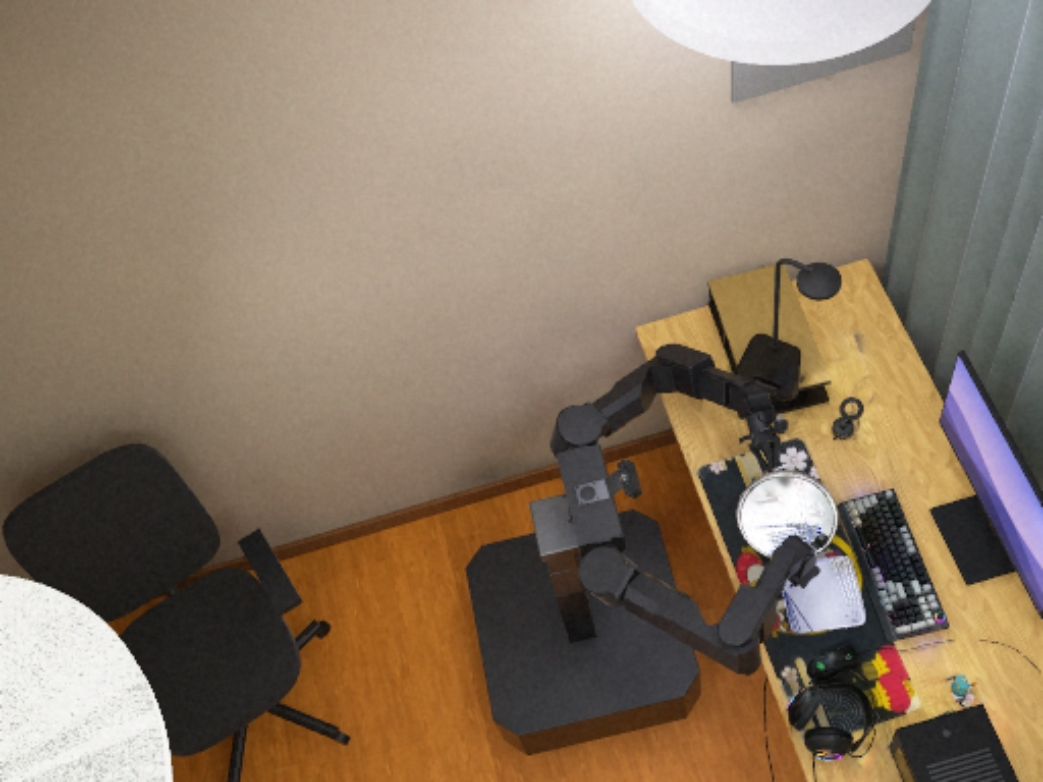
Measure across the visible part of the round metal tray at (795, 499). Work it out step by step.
Actual size ≈ 25.3 cm
Opposite edges: (737, 514), (837, 510)
Apparent size = √((837 - 737)² + (514 - 510)²) = 100 px
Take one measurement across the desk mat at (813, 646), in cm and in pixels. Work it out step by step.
Actual size ≈ 28.9 cm
Opposite edges: (772, 665), (878, 617)
Apparent size = √((878 - 772)² + (665 - 617)²) = 116 px
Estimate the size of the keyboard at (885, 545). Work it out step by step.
Actual size ≈ 37.9 cm
Opposite edges: (866, 495), (919, 635)
Apparent size = √((919 - 866)² + (635 - 495)²) = 150 px
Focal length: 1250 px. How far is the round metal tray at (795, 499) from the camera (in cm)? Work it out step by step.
Depth = focal length · actual size / apparent size = 1250 · 25.3 / 100 = 316.2 cm
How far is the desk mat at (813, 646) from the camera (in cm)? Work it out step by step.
Depth = focal length · actual size / apparent size = 1250 · 28.9 / 116 = 311.4 cm
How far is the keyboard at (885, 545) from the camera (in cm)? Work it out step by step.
Depth = focal length · actual size / apparent size = 1250 · 37.9 / 150 = 315.8 cm
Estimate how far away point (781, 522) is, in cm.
321.7
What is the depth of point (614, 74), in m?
2.791
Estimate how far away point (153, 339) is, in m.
3.136
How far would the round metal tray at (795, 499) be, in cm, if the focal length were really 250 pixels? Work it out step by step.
Depth = focal length · actual size / apparent size = 250 · 25.3 / 100 = 63.2 cm
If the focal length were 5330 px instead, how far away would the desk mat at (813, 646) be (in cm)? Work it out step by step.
Depth = focal length · actual size / apparent size = 5330 · 28.9 / 116 = 1327.9 cm
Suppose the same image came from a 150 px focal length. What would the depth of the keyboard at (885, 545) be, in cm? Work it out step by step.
Depth = focal length · actual size / apparent size = 150 · 37.9 / 150 = 37.9 cm
